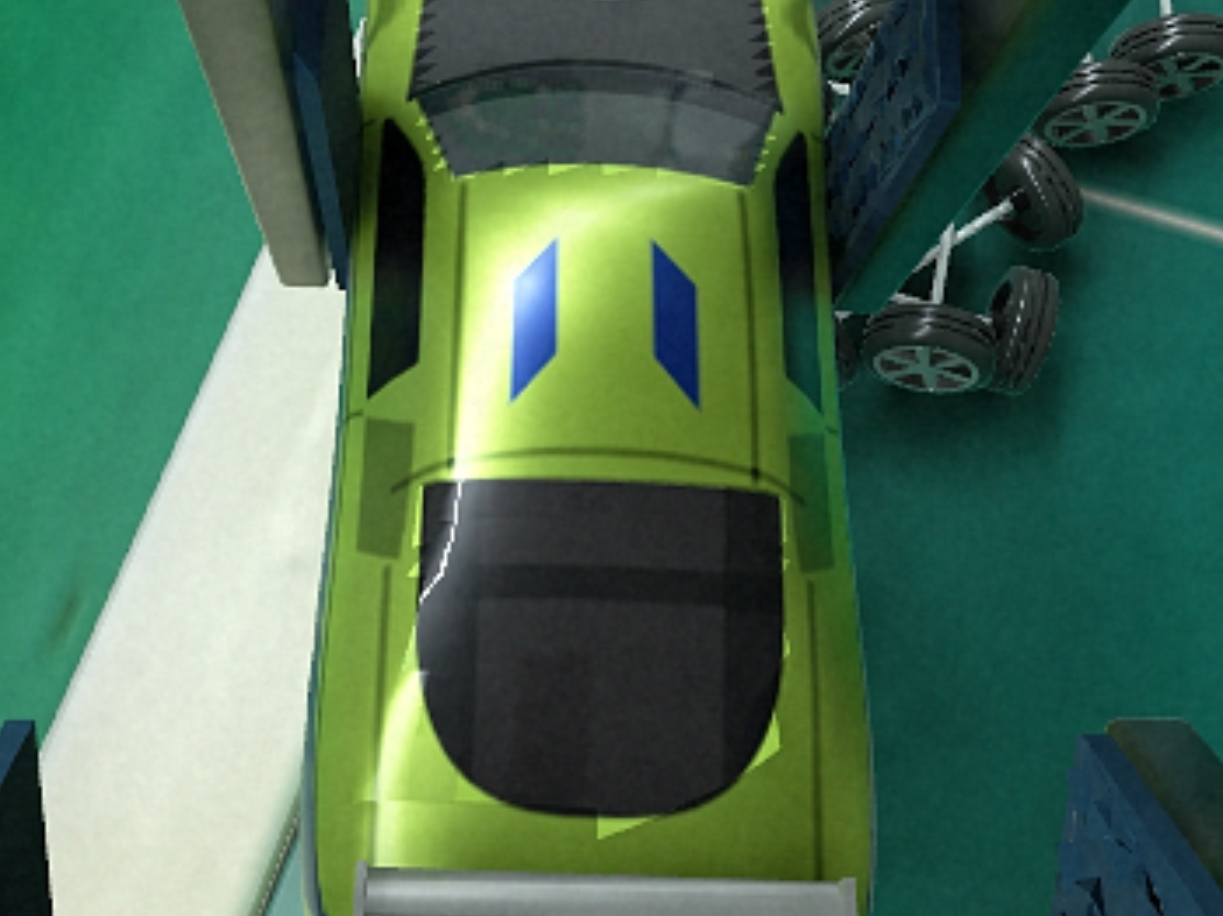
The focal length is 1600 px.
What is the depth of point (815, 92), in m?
0.183
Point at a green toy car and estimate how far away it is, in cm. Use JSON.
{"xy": [609, 267], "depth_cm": 15.4}
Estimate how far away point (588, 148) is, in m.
0.165
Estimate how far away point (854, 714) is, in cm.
14.8
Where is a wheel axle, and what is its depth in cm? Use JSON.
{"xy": [899, 358], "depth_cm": 25.3}
